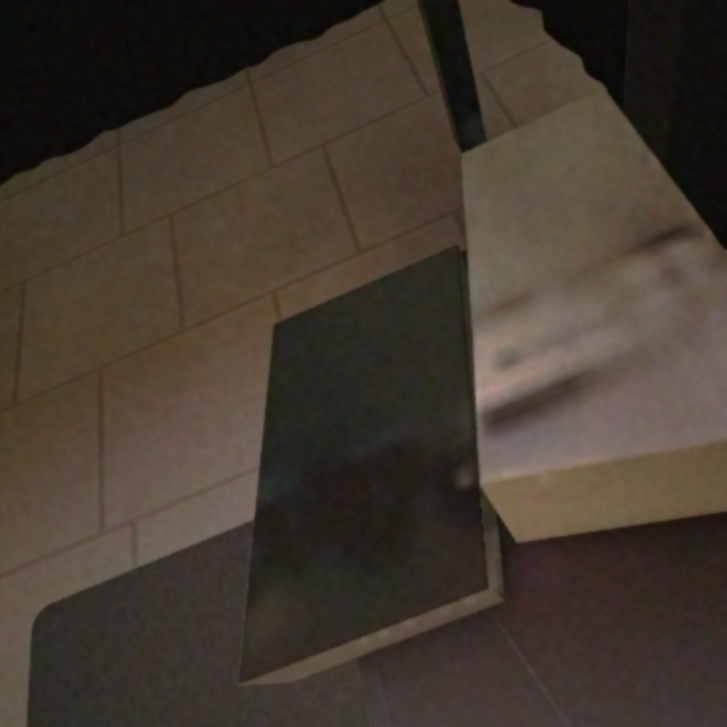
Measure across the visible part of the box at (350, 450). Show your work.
True size ≈ 13.3 cm
Opposite edges: (333, 298), (373, 651)
Size in pixels = √((373 − 333)² + (651 − 298)²) = 355 px
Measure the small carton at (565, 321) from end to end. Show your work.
True size ≈ 13.4 cm
Opposite edges: (463, 184), (708, 513)
Size in pixels = √((708 − 463)² + (513 − 184)²) = 410 px
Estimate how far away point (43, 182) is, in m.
1.347
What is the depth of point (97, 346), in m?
1.047
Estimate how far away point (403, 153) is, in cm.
107.3
